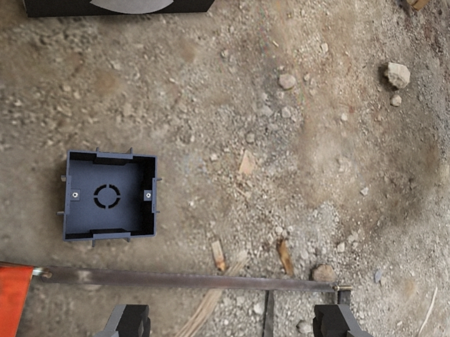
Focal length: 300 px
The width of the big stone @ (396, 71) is 1.6 inches.
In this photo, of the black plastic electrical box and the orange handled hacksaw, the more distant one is the black plastic electrical box.
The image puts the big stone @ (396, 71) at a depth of 16.4 inches.
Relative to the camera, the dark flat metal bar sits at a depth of 12.6 inches.
